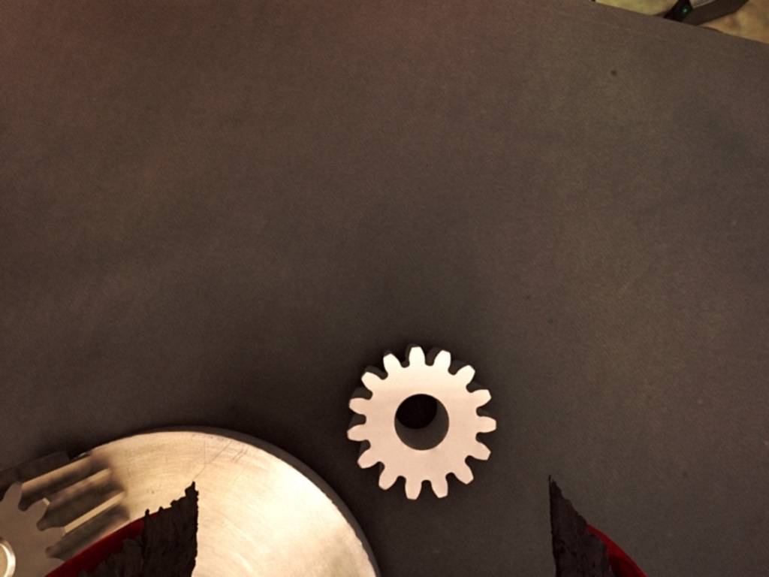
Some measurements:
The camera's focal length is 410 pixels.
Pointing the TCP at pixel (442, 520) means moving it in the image down.
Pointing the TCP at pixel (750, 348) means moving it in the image up.
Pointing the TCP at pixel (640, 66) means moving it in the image up.
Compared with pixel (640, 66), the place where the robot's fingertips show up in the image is lower.
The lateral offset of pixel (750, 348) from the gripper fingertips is 12.9 centimetres right.
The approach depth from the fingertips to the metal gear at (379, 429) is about 3.7 centimetres.
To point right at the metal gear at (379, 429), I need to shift 0.0 centimetres right and 0.2 centimetres up.
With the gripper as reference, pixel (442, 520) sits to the right.
